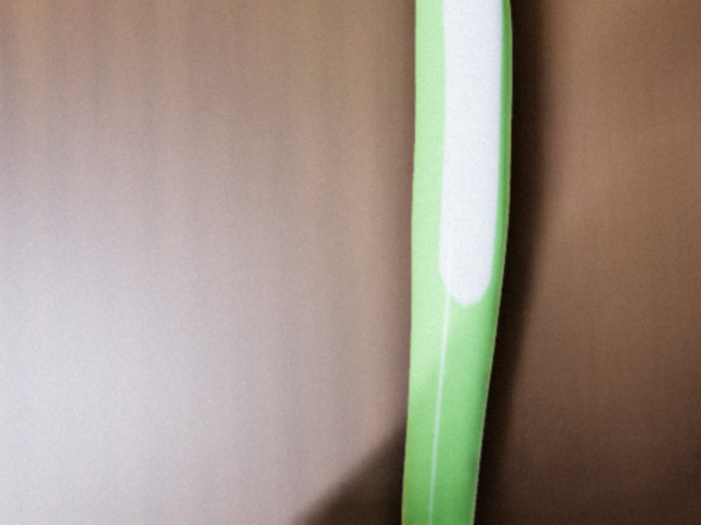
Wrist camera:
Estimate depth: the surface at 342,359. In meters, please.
0.108 meters
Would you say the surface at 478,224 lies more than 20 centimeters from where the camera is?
No
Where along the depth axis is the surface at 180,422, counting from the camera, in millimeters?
109 millimeters
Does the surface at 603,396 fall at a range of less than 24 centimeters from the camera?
Yes
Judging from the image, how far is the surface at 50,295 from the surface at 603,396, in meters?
0.064 meters
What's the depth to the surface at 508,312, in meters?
0.107 meters
